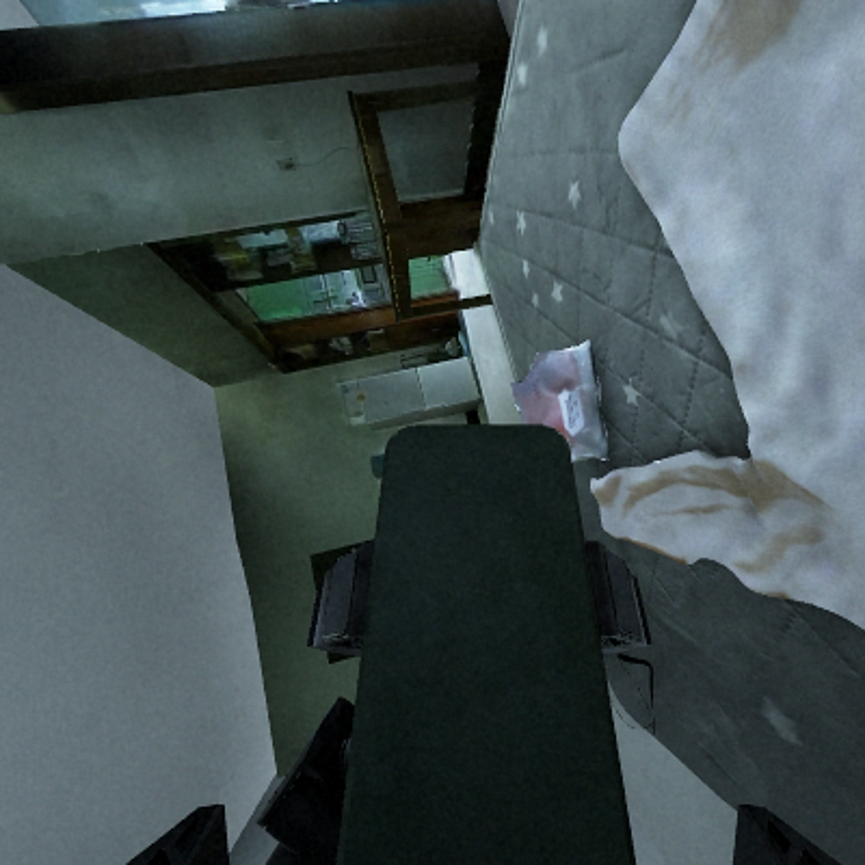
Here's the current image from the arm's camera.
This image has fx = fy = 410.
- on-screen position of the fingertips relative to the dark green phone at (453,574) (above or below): Below.
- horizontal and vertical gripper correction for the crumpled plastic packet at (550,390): 8 cm to the right; 8 cm up.
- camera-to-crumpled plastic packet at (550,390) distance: 38 cm.
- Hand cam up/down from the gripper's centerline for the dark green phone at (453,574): Up.
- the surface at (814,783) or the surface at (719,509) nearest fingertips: The surface at (719,509).
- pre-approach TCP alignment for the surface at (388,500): 3 cm to the left; 5 cm up.
